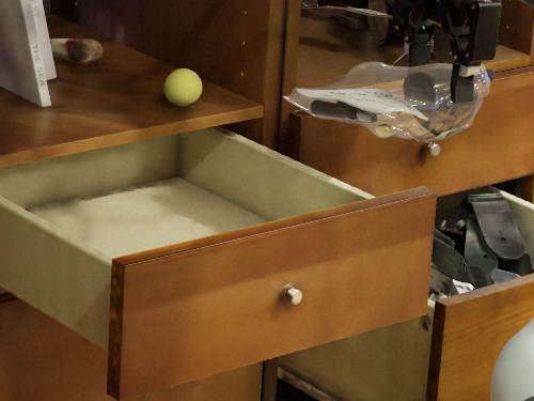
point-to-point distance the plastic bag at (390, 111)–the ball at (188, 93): 0.23 meters.
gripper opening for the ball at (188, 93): 0.04 meters.
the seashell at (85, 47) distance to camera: 2.31 meters.
